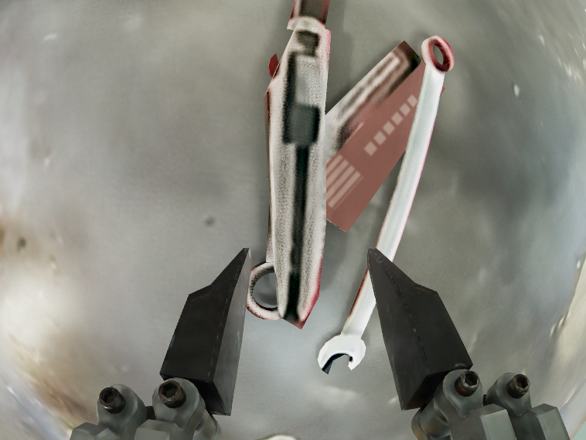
Query: Next: depth of pixel (420, 113) minus depth of the grey utility knife at (309, 49).
Result: 3.0cm
Query: Please tell me the depth of the large silver combination wrench at (414, 162) as seen from the camera.
Result: 14.2cm
Query: Which has the larger depth value, pixel (277, 316) or pixel (243, 264)?
Result: pixel (277, 316)
Query: For this image, determine the depth of pixel (517, 427).
Result: 3.2cm
Query: quick check: pixel (297, 90) or pixel (359, 163) closer to cam?
Result: pixel (297, 90)
Query: Guess how far pixel (287, 210) is from the lens.
Result: 11.6cm
Query: Could you tell me how far apart the large silver combination wrench at (414, 162) and the grey utility knife at (309, 49) really are?
Result: 8.1cm
